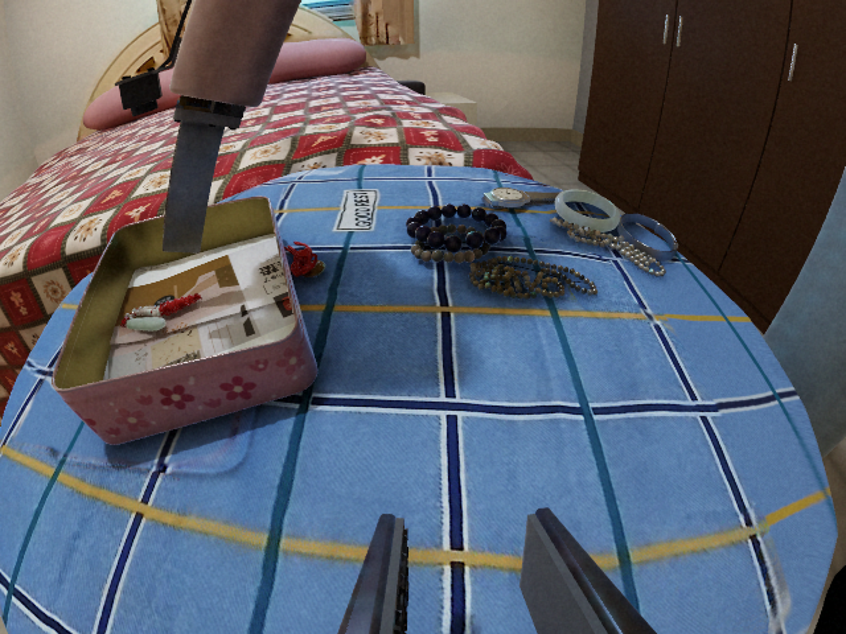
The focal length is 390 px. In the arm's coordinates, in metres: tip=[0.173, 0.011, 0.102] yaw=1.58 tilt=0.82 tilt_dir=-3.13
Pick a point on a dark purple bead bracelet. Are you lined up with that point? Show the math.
Dark purple bead bracelet: pixel (413, 225)
Spot straight below the gripper: (451, 588)
Offset right in the image ≈ -0.019 m
Offset up in the image ≈ 0.264 m
Image right, in the arm's axes = (cos(yaw), sin(yaw)) = (cos(1.58), sin(1.58)) = (-0.009, 1.000)
Image up, in the arm's axes = (-sin(yaw), cos(yaw)) = (-1.000, -0.009)
Move = offset right · image right + offset up · image up = -0.019 · (-0.009, 1.000) + 0.264 · (-1.000, -0.009) = (-0.264, -0.021) m
Target = tip + move = (0.173, 0.011) + (-0.264, -0.021) = (-0.091, -0.010) m
Length of the move = √((-0.264)² + (-0.021)²) = 0.265 m
Lined up (within 0.02 m)? 0.265 ≥ 0.02, so no
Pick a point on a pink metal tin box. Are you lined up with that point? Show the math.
Pink metal tin box: pixel (246, 373)
Spot straight below the gripper: (451, 588)
Offset right in the image ≈ -0.101 m
Offset up in the image ≈ 0.094 m
Image right, in the arm's axes = (cos(yaw), sin(yaw)) = (cos(1.58), sin(1.58)) = (-0.009, 1.000)
Image up, in the arm's axes = (-sin(yaw), cos(yaw)) = (-1.000, -0.009)
Move = offset right · image right + offset up · image up = -0.101 · (-0.009, 1.000) + 0.094 · (-1.000, -0.009) = (-0.093, -0.102) m
Target = tip + move = (0.173, 0.011) + (-0.093, -0.102) = (0.080, -0.091) m
Length of the move = √((-0.093)² + (-0.102)²) = 0.138 m
Lined up (within 0.02 m)? 0.138 ≥ 0.02, so no
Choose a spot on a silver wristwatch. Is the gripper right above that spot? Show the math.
Silver wristwatch: pixel (549, 198)
Spot straight below the gripper: (451, 588)
Offset right in the image ≈ 0.127 m
Offset up in the image ≈ 0.353 m
Image right, in the arm's axes = (cos(yaw), sin(yaw)) = (cos(1.58), sin(1.58)) = (-0.009, 1.000)
Image up, in the arm's axes = (-sin(yaw), cos(yaw)) = (-1.000, -0.009)
Move = offset right · image right + offset up · image up = 0.127 · (-0.009, 1.000) + 0.353 · (-1.000, -0.009) = (-0.354, 0.124) m
Target = tip + move = (0.173, 0.011) + (-0.354, 0.124) = (-0.181, 0.135) m
Length of the move = √((-0.354)² + 0.124²) = 0.375 m
Lined up (within 0.02 m)? 0.375 ≥ 0.02, so no
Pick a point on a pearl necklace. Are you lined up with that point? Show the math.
Pearl necklace: pixel (621, 245)
Spot straight below the gripper: (451, 588)
Offset right in the image ≈ 0.173 m
Offset up in the image ≈ 0.258 m
Image right, in the arm's axes = (cos(yaw), sin(yaw)) = (cos(1.58), sin(1.58)) = (-0.009, 1.000)
Image up, in the arm's axes = (-sin(yaw), cos(yaw)) = (-1.000, -0.009)
Move = offset right · image right + offset up · image up = 0.173 · (-0.009, 1.000) + 0.258 · (-1.000, -0.009) = (-0.260, 0.171) m
Target = tip + move = (0.173, 0.011) + (-0.260, 0.171) = (-0.087, 0.182) m
Length of the move = √((-0.260)² + 0.171²) = 0.311 m
Lined up (within 0.02 m)? 0.311 ≥ 0.02, so no
